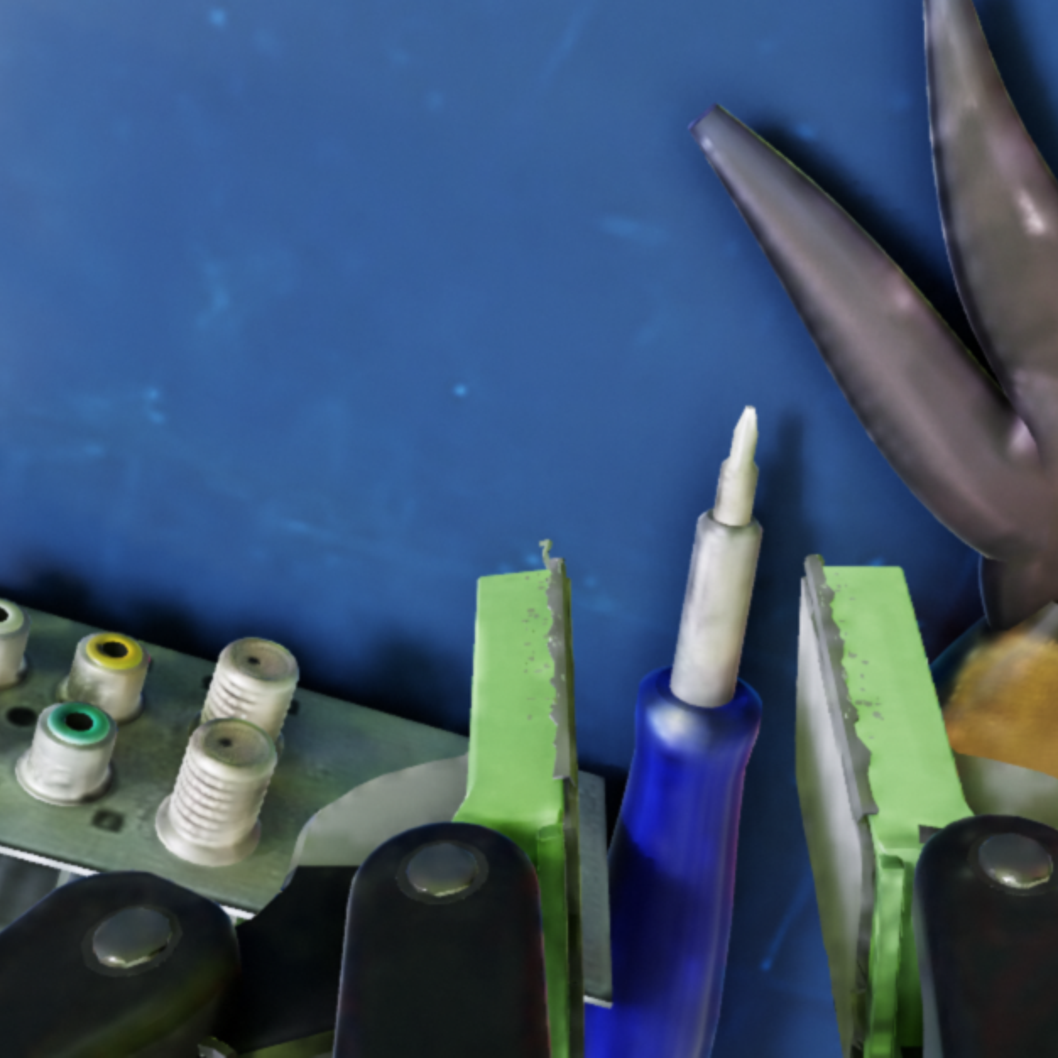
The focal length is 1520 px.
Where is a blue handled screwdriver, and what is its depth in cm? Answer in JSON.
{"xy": [702, 751], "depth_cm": 18.1}
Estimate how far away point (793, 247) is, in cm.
16.2
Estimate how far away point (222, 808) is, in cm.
15.7
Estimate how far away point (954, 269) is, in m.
0.17
